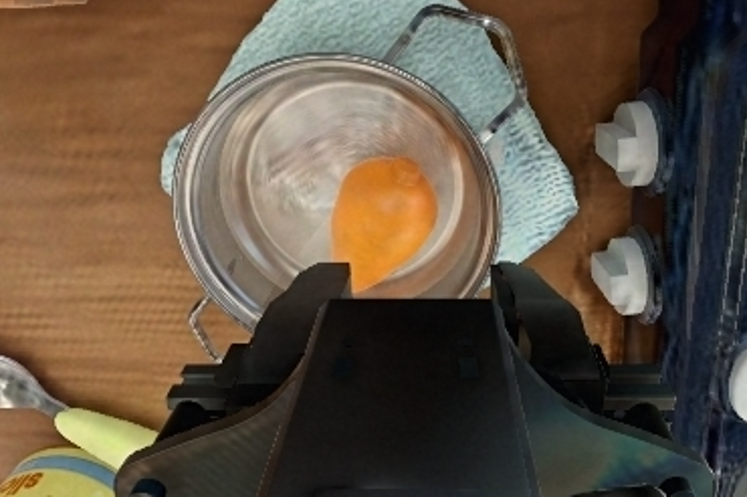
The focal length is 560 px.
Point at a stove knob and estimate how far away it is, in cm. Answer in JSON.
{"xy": [612, 267], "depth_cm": 19.7}
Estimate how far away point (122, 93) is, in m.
0.197
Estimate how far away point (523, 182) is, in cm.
20.1
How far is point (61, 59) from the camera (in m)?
0.193
